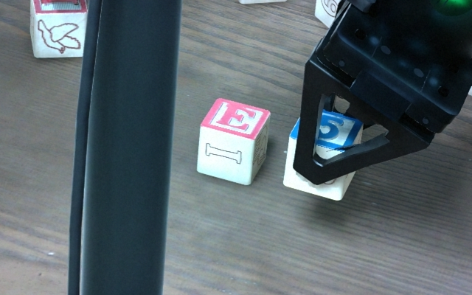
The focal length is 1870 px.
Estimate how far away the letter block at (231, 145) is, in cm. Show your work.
Actual size ≈ 4.1 cm
Edge pixels: (223, 179), (242, 104)
Apparent size = sqrt((242 - 223)^2 + (179 - 104)^2) = 77 px
Depth = focal length * actual size / apparent size = 1870 * 4.1 / 77 = 99.6 cm
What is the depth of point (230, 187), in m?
0.980
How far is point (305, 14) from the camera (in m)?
1.126
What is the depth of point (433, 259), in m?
0.945
